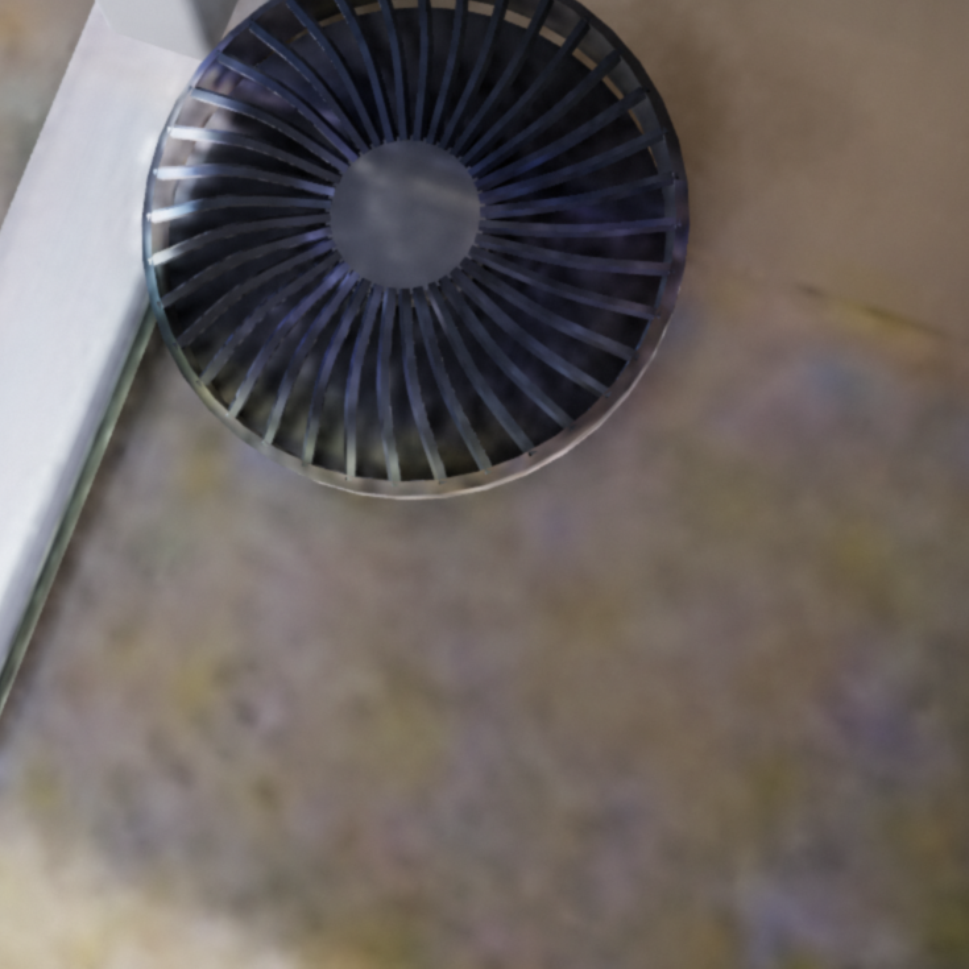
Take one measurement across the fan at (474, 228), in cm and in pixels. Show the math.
Actual span ≈ 20.8 cm
Edge pixels: (142, 228), (689, 228)
Apparent span = 689 - 142 = 547 px
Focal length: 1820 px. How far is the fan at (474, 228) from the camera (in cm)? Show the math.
Depth = focal length × actual span / apparent span = 1820 × 20.8 / 547 = 69.2 cm
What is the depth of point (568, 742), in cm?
71.0
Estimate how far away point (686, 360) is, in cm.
73.8
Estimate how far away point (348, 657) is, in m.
0.728
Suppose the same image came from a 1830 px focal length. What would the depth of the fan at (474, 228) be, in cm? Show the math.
Depth = focal length × actual span / apparent span = 1830 × 20.8 / 547 = 69.6 cm
